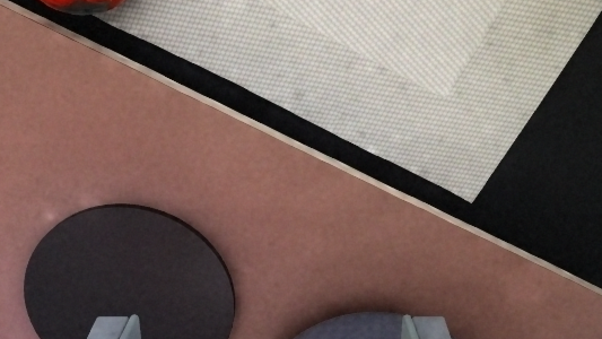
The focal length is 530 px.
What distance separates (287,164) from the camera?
9.16 inches

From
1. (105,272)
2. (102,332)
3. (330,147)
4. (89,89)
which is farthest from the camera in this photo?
(330,147)

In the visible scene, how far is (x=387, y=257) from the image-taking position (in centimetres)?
24.7

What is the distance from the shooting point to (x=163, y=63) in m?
0.26

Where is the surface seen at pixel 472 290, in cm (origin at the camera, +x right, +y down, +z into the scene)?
(8.1, 5.7, 25.3)

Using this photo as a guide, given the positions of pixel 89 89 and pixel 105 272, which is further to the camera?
pixel 105 272

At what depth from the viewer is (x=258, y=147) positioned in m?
0.23

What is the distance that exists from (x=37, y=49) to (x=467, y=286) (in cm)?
21.6

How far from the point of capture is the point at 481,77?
0.26 meters

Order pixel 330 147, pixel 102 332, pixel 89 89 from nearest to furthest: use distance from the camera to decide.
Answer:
1. pixel 102 332
2. pixel 89 89
3. pixel 330 147

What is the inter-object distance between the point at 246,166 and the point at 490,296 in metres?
0.13

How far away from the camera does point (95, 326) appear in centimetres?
15.1

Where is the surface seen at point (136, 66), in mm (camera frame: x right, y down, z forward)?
(-70, -44, 226)

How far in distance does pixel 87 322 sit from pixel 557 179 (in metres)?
0.25

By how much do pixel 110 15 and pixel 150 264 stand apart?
0.12 meters

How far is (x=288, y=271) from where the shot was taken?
0.819 ft

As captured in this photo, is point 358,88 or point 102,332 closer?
point 102,332

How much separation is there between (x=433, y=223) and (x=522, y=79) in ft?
0.28

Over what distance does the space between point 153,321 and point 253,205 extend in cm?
7.7

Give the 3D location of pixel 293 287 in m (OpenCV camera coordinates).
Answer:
(-0.004, 0.056, 0.252)

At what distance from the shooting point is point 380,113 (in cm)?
26.6

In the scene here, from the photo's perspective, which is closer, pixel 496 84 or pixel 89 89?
pixel 89 89

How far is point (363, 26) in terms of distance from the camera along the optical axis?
25.3 cm
